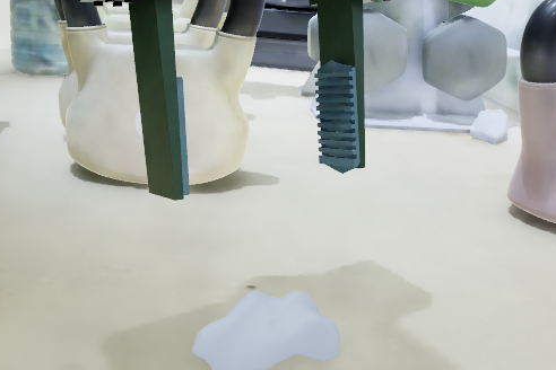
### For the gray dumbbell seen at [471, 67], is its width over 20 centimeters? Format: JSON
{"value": false}

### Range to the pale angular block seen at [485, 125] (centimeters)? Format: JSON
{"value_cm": 66.0}

